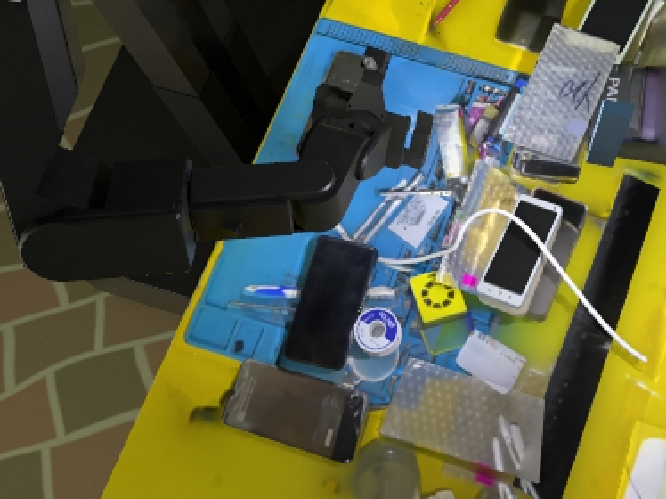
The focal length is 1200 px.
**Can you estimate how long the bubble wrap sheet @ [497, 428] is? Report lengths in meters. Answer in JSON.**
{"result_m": 0.19}

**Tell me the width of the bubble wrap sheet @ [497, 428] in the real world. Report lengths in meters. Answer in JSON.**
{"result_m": 0.10}

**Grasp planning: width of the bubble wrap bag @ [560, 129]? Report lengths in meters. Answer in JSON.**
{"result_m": 0.09}

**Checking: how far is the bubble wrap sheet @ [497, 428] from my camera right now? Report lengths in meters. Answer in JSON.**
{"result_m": 1.41}

